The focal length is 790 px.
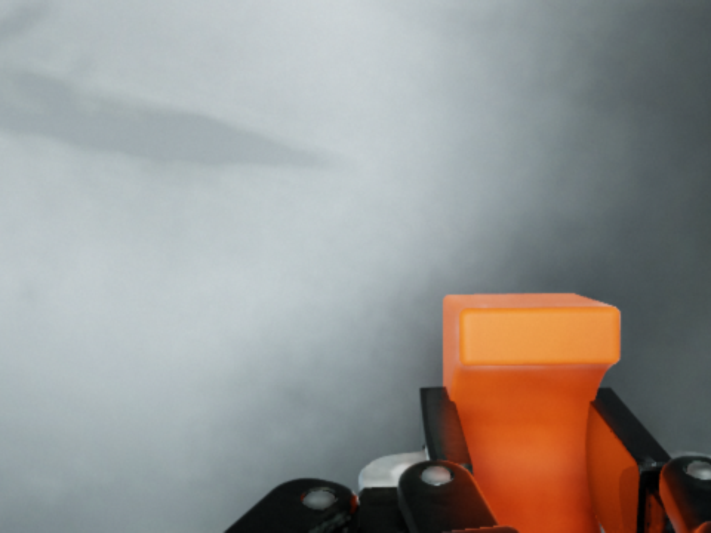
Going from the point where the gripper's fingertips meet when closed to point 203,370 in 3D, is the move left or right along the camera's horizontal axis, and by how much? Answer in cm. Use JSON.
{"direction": "left", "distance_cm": 7.7}

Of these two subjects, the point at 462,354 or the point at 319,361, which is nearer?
the point at 462,354

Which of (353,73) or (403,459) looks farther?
(353,73)

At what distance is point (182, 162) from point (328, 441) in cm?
9.0

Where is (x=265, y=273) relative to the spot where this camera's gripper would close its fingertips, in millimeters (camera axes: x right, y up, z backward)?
(-59, 33, -57)

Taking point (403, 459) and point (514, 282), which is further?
point (514, 282)

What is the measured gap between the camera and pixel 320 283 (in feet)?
0.745

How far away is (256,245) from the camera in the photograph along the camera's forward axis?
0.226 m

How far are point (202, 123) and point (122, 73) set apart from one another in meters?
0.025

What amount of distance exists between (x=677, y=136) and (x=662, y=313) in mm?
51

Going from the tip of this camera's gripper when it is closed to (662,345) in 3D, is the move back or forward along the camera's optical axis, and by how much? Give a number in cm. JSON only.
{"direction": "forward", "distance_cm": 6.0}

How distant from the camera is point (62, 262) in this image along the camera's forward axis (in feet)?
0.741

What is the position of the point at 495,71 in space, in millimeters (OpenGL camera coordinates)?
(40, 55, -223)

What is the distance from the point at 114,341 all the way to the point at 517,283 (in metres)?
0.116

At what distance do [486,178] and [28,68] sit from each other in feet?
0.426

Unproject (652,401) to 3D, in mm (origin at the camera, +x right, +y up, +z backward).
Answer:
(88, -40, -231)

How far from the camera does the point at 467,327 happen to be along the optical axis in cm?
14.2

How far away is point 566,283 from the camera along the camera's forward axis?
22.8 cm

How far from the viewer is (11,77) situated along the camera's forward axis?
22.2cm

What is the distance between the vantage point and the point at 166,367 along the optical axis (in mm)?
228

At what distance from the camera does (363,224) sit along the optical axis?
22.6 cm

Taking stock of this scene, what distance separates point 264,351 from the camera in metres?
0.228

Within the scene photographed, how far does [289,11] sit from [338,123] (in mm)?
34

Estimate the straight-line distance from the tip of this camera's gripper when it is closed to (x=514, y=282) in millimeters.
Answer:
67

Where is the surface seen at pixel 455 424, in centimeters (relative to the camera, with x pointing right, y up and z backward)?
(1.9, -3.0, -14.8)
